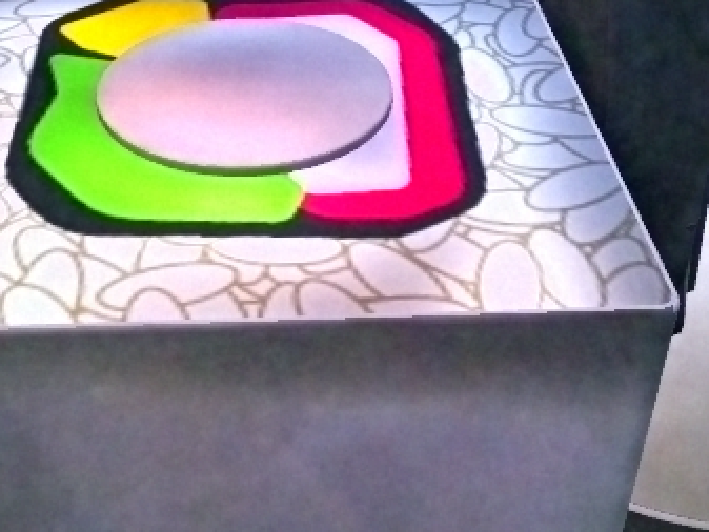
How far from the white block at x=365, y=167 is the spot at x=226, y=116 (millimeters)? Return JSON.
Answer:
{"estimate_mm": 8}
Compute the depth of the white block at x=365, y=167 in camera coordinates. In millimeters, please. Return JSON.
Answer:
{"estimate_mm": 60}
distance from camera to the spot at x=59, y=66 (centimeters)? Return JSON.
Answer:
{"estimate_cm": 6.7}
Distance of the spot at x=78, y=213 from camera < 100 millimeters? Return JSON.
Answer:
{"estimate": true}
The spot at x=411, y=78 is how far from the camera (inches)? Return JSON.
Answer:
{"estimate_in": 2.6}
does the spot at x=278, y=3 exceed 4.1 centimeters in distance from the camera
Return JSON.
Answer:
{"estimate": true}
